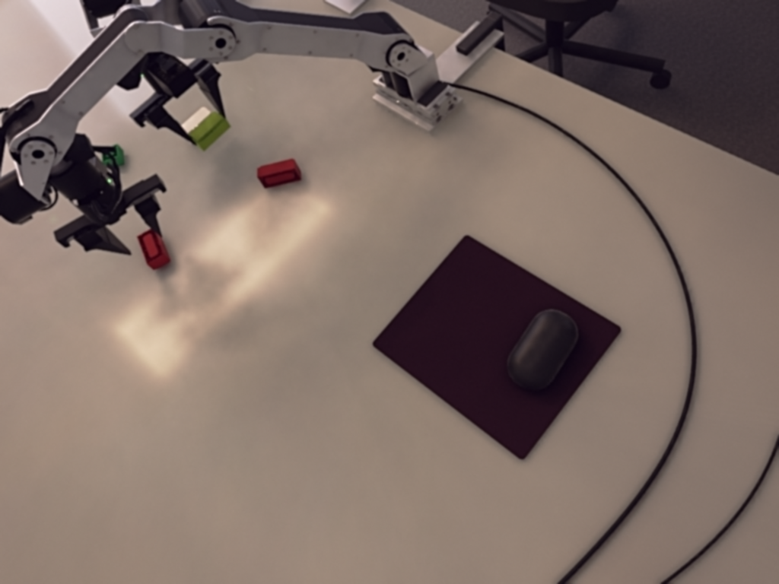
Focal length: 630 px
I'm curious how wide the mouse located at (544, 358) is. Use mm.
58 mm.
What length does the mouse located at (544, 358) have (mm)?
104 mm.
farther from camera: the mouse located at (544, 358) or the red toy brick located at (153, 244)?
The red toy brick.
